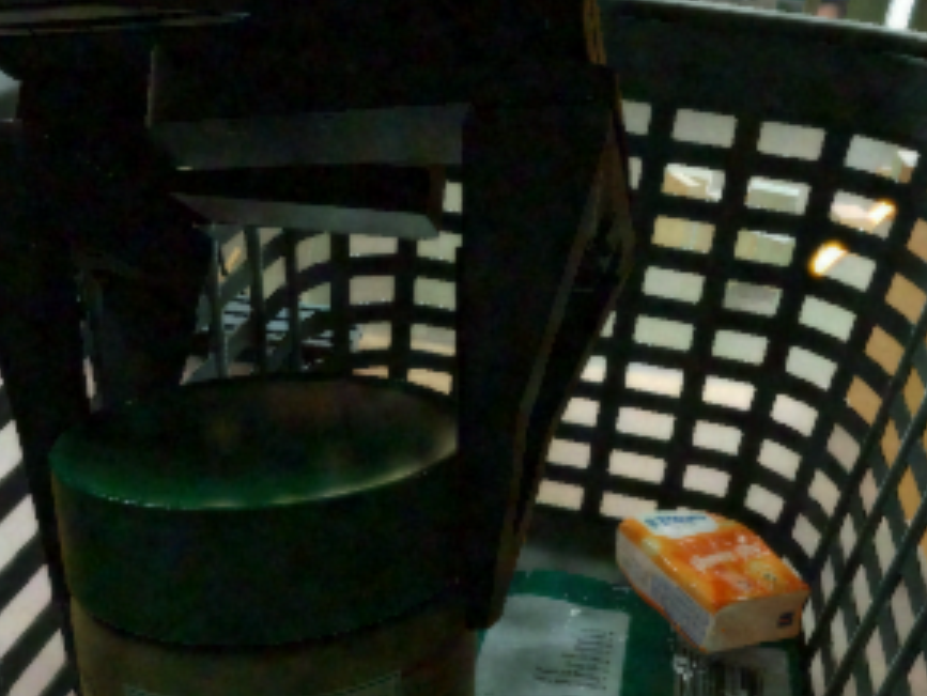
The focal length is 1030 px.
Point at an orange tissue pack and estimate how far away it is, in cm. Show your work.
Pixel: (761, 604)
Edges: (642, 513), (775, 640)
Size in pixels = √((775 − 642)² + (640 − 513)²) = 184 px
True size ≈ 7.7 cm
Distance = focal length × true size ÷ size in pixels = 1030 × 7.7 ÷ 184 = 43.1 cm
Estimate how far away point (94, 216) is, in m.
0.176
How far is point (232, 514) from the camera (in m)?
0.134
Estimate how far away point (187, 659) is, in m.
0.142
